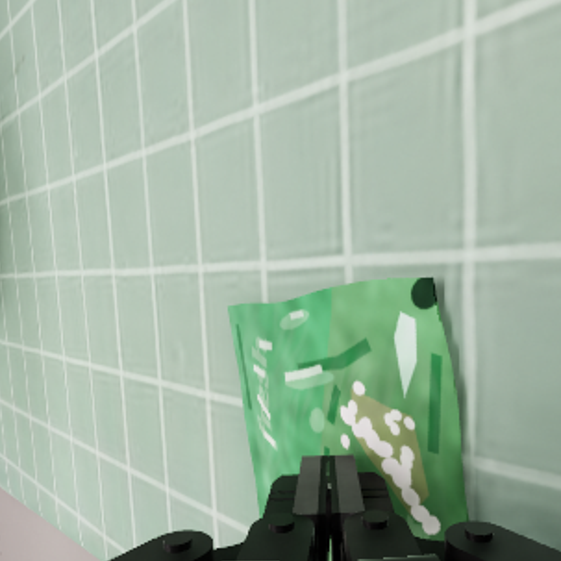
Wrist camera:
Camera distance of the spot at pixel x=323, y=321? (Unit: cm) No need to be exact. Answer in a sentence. Seen from the camera, the spot at pixel x=323, y=321 lies at a depth of 16 centimeters.
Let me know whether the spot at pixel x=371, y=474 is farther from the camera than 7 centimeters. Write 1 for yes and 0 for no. 1
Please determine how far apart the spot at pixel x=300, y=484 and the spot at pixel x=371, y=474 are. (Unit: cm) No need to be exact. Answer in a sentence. Measured point to point, the spot at pixel x=300, y=484 and the spot at pixel x=371, y=474 are 2 centimeters apart.
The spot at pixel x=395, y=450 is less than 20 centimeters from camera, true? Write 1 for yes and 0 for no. 1
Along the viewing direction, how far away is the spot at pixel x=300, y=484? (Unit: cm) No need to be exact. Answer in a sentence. The spot at pixel x=300, y=484 appears at a camera distance of 13 centimeters.
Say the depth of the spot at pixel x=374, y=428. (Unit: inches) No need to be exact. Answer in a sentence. From the viewpoint of this photo, the spot at pixel x=374, y=428 is 6 inches away.
